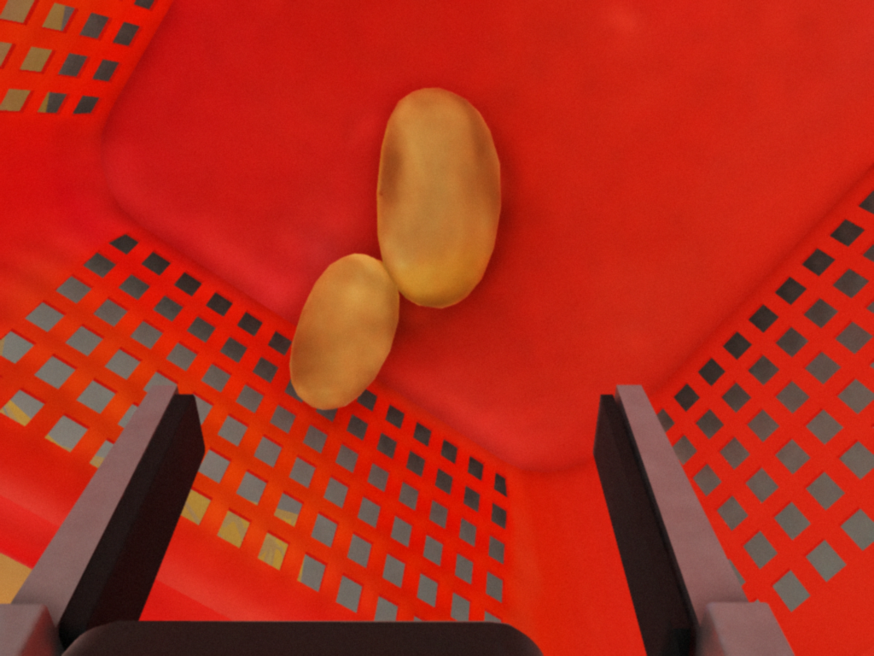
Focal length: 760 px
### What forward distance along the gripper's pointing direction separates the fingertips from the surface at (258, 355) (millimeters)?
74 millimeters

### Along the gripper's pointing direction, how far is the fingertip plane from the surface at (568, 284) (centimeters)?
9.8 centimeters

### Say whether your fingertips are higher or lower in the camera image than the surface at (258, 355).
lower

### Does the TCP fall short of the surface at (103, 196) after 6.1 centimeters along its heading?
yes

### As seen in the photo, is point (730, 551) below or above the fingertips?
below

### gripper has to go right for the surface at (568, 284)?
yes

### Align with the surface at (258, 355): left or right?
left

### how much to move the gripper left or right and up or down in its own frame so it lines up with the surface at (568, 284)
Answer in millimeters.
45 millimeters to the right, then 26 millimeters down

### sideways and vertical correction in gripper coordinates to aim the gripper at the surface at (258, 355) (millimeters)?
42 millimeters to the left, then 36 millimeters down

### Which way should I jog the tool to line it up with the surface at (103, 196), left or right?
left

